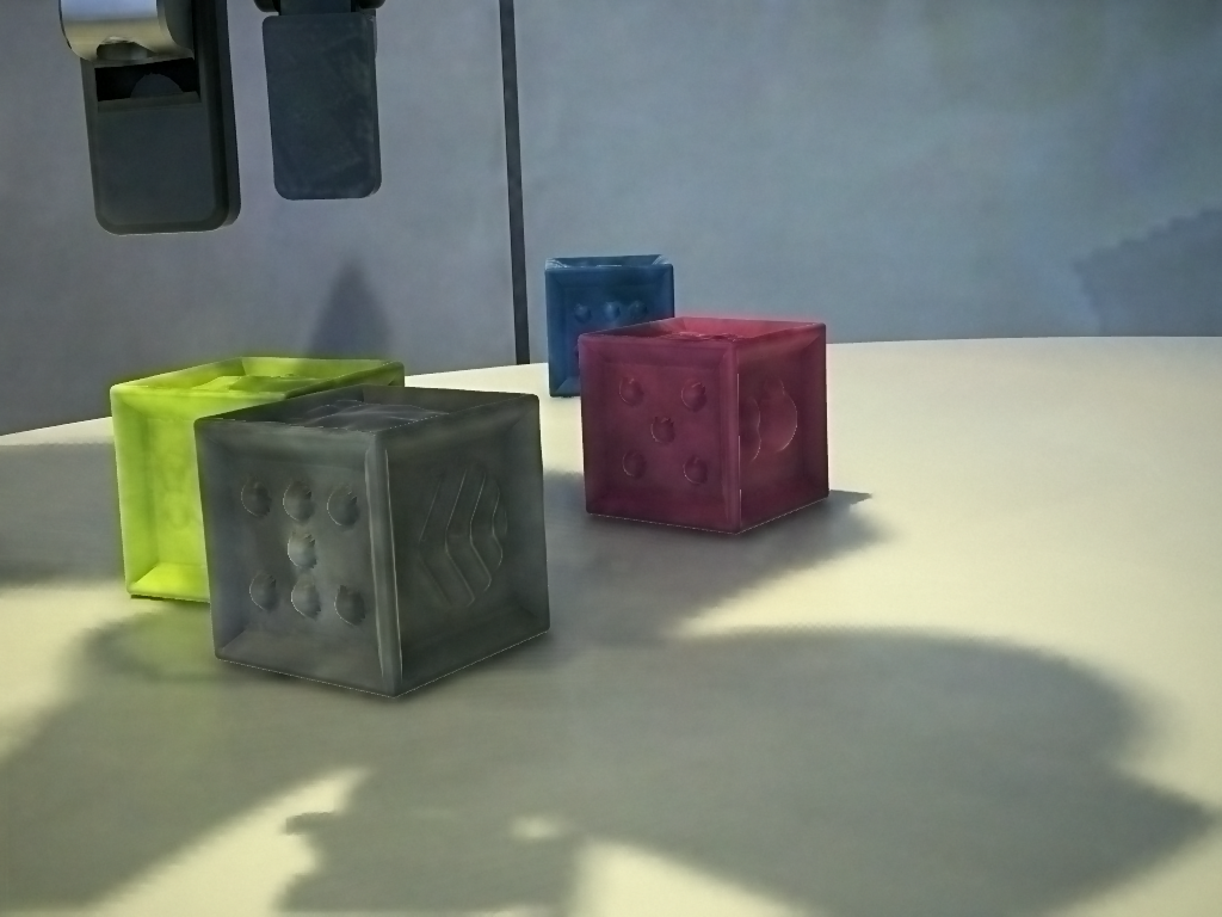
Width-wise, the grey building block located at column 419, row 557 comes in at 74 millimeters.
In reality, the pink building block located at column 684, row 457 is 73 millimeters wide.
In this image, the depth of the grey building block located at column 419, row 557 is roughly 349 millimeters.
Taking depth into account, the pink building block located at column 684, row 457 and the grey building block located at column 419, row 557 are 143 millimeters apart.
